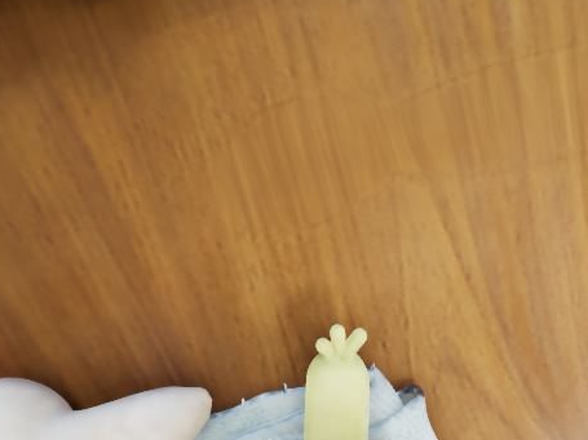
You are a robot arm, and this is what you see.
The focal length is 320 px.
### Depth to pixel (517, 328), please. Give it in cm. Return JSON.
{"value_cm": 11.4}

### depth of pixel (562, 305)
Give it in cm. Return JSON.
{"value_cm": 11.1}

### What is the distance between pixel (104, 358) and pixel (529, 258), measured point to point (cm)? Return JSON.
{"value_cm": 16.1}

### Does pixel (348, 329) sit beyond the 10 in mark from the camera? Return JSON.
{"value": false}

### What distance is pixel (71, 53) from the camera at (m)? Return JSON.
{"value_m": 0.105}

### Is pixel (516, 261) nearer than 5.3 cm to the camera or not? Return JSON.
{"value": false}

